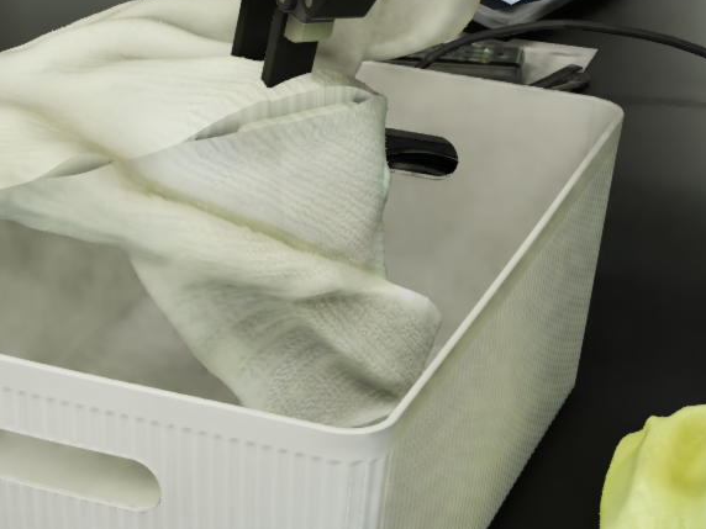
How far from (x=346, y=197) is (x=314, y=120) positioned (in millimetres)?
44

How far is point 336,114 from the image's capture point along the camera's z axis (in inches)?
37.11

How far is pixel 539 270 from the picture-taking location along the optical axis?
3.383ft

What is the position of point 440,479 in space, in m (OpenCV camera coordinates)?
(0.037, 0.093, 0.943)

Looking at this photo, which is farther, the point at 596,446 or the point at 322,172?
the point at 596,446

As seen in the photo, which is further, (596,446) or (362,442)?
(596,446)

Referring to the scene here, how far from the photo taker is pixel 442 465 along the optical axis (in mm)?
941

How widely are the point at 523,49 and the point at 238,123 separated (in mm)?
729

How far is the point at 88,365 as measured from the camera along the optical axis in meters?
1.211

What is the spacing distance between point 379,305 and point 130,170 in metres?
0.147

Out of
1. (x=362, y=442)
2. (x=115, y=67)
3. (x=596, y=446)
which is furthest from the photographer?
(x=596, y=446)

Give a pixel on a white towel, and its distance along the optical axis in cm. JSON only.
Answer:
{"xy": [253, 248], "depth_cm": 94.2}

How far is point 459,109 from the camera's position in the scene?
1.182 m

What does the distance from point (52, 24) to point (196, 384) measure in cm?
61.2

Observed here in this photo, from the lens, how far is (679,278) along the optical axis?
1.333 m

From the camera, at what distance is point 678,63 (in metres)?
1.666

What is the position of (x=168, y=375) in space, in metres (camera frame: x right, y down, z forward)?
(-0.102, 0.061, 1.202)

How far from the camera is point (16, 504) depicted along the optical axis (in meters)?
0.913
